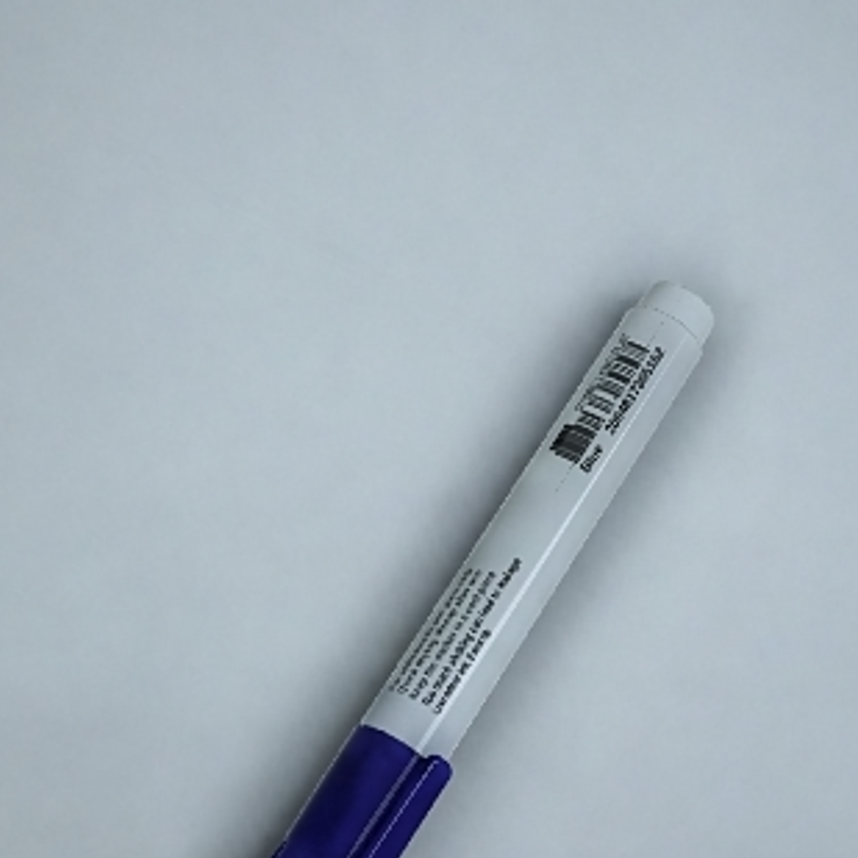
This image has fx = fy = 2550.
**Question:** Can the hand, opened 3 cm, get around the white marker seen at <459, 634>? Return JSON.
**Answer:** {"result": true}

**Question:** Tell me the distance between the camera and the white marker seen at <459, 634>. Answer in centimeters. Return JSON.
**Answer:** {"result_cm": 41}

